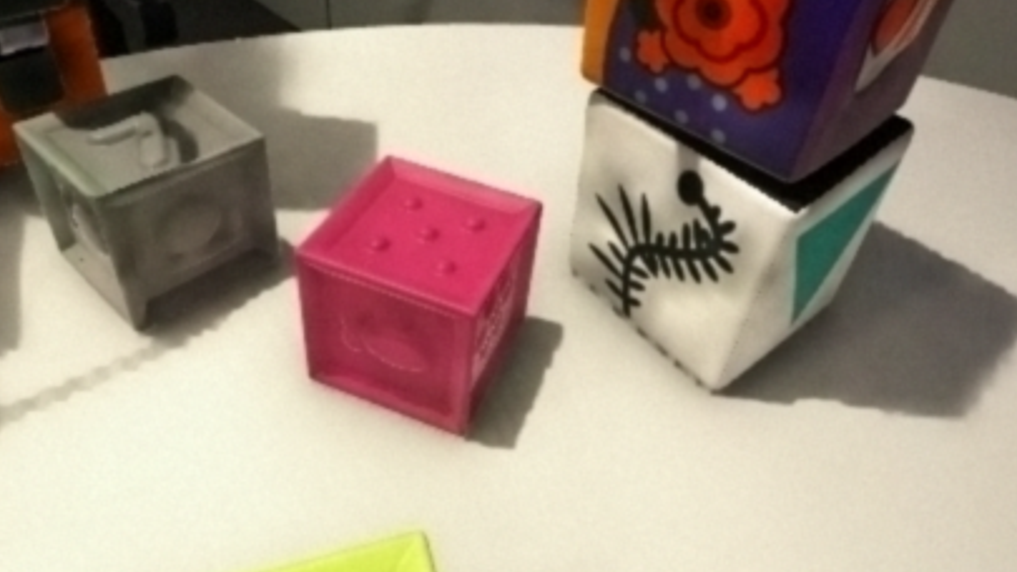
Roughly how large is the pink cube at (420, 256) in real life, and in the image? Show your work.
True size ≈ 7.3 cm
Endpoints: (365, 400), (452, 176)
Size in pixels = √((452 - 365)² + (400 - 176)²) = 240 px
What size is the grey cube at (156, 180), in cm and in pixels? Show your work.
True size ≈ 7.5 cm
Endpoints: (121, 90), (203, 300)
Size in pixels = √((203 - 121)² + (300 - 90)²) = 225 px
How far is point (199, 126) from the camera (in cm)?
24.2
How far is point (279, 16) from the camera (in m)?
2.068
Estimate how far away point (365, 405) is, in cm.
22.2
